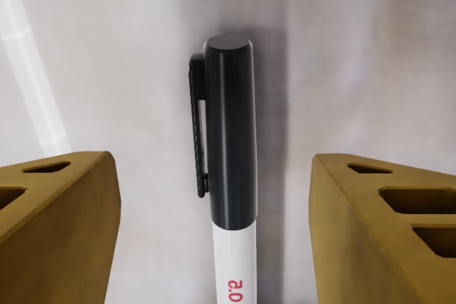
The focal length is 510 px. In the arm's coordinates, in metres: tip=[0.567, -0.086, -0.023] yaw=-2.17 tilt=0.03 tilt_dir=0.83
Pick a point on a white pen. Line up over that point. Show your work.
White pen: pixel (241, 250)
Where the gripper would land: (220, 138)
Error right in the image ≈ 0.004 m
Error up in the image ≈ -0.031 m
Image right, in the arm's axes = (cos(yaw), sin(yaw)) = (cos(-2.17), sin(-2.17)) = (-0.564, -0.826)
Image up, in the arm's axes = (-sin(yaw), cos(yaw)) = (0.826, -0.564)
Move = error right * image right + error up * image up = 0.004 * (-0.564, -0.826) + (-0.031) * (0.826, -0.564) = (-0.028, 0.014) m
Goal = tip + move = (0.567, -0.086) + (-0.028, 0.014) = (0.539, -0.072) m
Distance to move = sqrt((-0.028)^2 + 0.014^2) = 0.031 m
Lined up already (within 0.02 m)? 0.031 >= 0.02, so no
